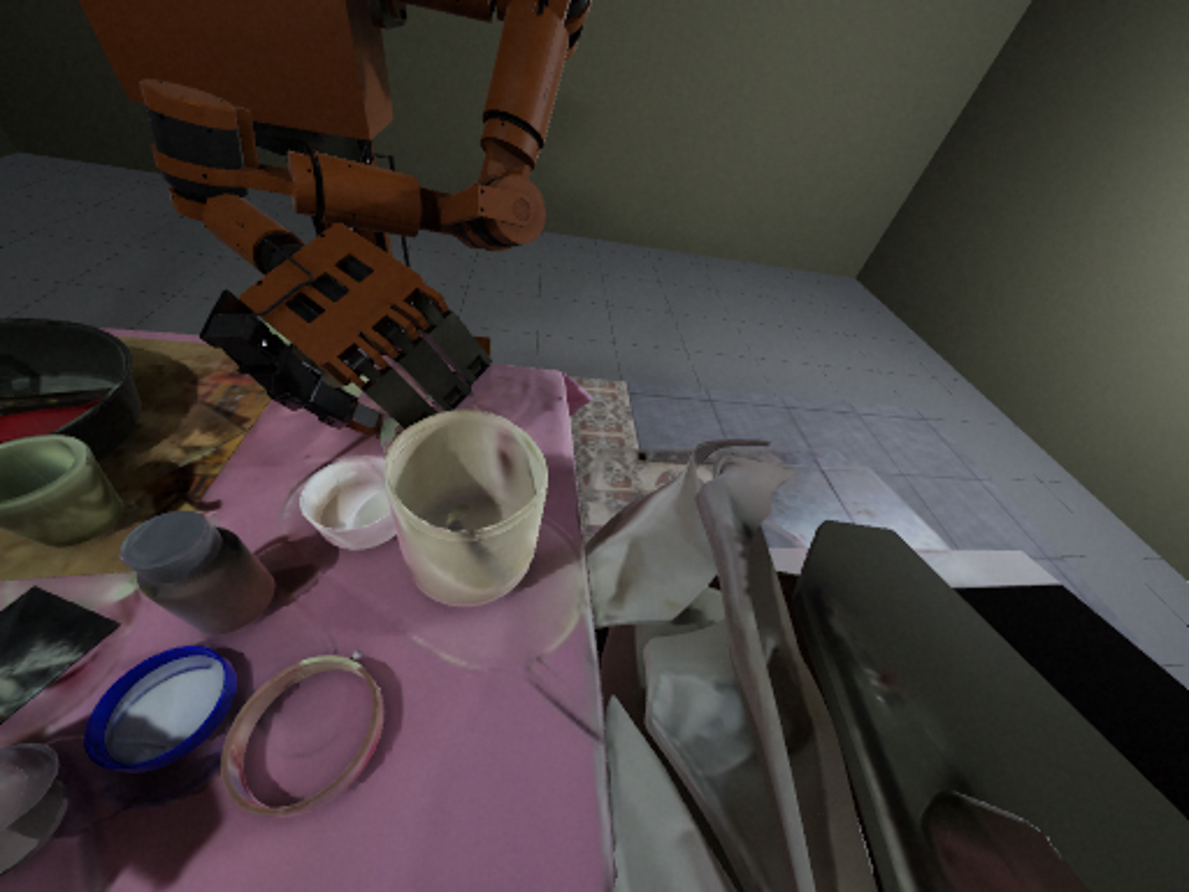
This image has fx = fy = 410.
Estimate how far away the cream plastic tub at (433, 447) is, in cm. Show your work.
Actual span ≈ 16.9 cm
Edge pixels: (466, 408), (466, 606)
Span in pixels = 606 - 408 = 198 px
Distance = focal length × actual span / span in pixels = 410 × 16.9 / 198 = 35.0 cm
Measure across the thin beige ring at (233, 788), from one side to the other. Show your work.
Actual span ≈ 9.2 cm
Edge pixels: (255, 691), (349, 784)
Span in pixels = √((349 - 255)² + (784 - 691)²) = 132 px
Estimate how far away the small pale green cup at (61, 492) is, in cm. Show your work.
Actual span ≈ 9.1 cm
Edge pixels: (61, 434), (61, 545)
Span in pixels = 545 - 434 = 111 px
Distance = focal length × actual span / span in pixels = 410 × 9.1 / 111 = 33.6 cm
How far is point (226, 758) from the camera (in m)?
0.262
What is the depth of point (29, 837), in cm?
23.9
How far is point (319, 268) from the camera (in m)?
0.382
